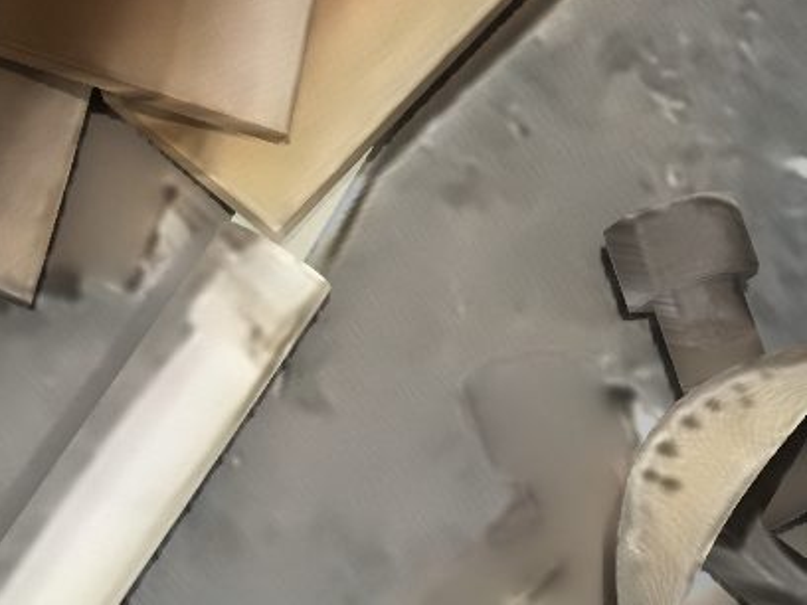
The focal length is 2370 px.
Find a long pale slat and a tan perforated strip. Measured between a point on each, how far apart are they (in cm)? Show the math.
Long pale slat: at (137, 432), depth: about 54.9 cm
Tan perforated strip: at (717, 445), depth: about 51.1 cm
Offset in the image plane: about 12.6 cm
Depth offset = 54.9 - 51.1 = 3.8 cm
Total distance = sqrt(offset in the image plane^2 + depth offset^2) = sqrt(12.6^2 + 3.8^2) = 13.2 cm
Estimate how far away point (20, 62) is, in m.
0.565
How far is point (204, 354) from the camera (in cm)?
55.7
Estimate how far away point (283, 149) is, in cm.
57.3
